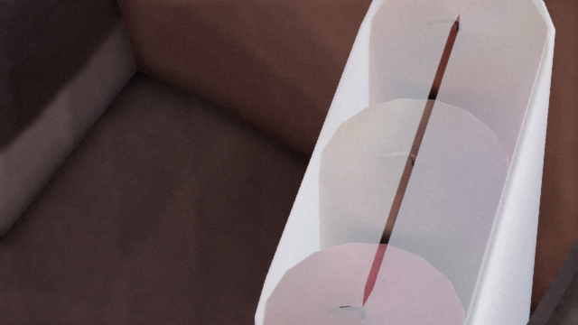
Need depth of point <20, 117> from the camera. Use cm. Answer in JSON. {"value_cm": 74.5}
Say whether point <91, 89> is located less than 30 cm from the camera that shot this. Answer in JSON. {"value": false}
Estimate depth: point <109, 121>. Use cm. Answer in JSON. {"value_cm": 80.2}
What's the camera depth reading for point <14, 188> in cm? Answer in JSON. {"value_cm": 76.0}
